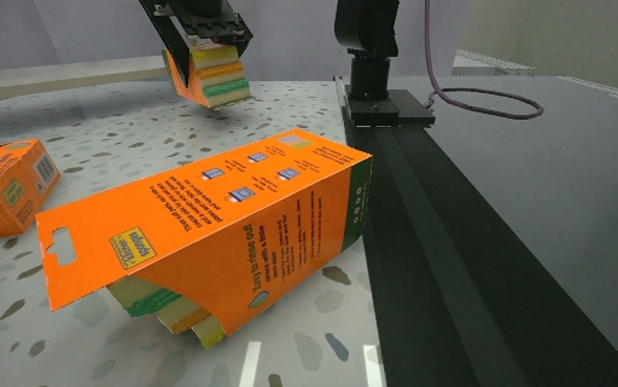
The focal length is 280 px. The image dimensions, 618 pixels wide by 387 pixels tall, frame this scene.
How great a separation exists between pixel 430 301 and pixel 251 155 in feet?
0.45

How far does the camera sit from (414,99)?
0.49m

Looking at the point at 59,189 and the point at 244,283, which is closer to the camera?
the point at 244,283

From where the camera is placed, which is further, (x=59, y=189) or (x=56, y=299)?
(x=59, y=189)

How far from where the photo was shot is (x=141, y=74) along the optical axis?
471 mm

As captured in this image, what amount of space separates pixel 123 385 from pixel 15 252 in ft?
0.51

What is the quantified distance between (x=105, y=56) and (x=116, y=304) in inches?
33.12

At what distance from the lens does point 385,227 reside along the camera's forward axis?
21.5 centimetres

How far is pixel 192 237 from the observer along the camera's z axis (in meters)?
0.11

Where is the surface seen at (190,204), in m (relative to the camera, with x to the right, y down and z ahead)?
(-0.056, 0.005, 0.129)

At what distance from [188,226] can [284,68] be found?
71.5cm

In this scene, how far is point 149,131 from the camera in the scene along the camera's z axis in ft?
1.35

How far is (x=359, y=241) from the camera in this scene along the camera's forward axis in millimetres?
207

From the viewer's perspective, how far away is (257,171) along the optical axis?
0.517 feet

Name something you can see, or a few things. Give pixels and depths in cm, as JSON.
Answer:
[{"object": "orange sponge box", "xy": [219, 225], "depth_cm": 11.6}]

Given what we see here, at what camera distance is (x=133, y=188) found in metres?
0.14

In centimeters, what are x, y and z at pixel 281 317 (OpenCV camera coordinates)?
(-1.5, 7.0, 15.5)

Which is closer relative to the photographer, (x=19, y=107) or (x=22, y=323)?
(x=22, y=323)
